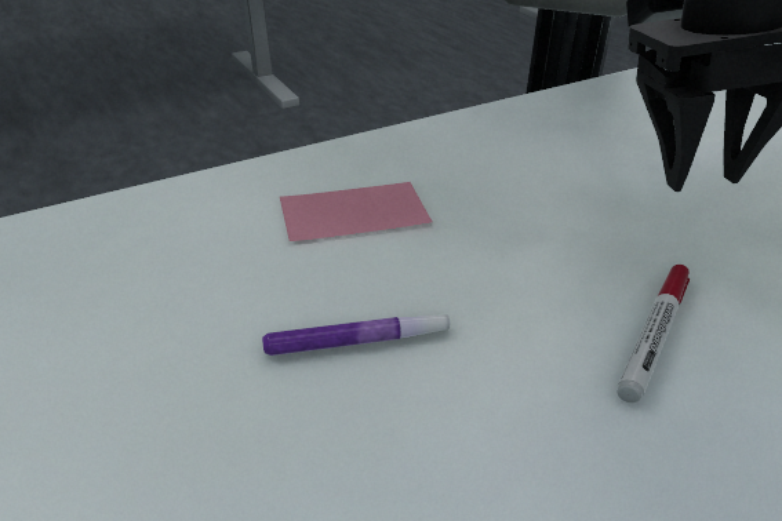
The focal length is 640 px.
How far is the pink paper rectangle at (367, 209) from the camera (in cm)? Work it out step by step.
Real size ~ 12.2 cm
Endpoints: (284, 219), (421, 203)
Size in the image = sqrt((421 - 284)**2 + (219 - 203)**2) = 138 px
Distance from the camera = focal length * real size / size in the image = 640 * 12.2 / 138 = 56.6 cm
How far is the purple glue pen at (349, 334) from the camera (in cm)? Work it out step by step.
Real size ~ 9.1 cm
Endpoints: (263, 345), (399, 328)
Size in the image = sqrt((399 - 263)**2 + (345 - 328)**2) = 137 px
Distance from the camera = focal length * real size / size in the image = 640 * 9.1 / 137 = 42.5 cm
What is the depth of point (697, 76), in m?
0.37
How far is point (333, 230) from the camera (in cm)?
53.8
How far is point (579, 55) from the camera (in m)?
0.93
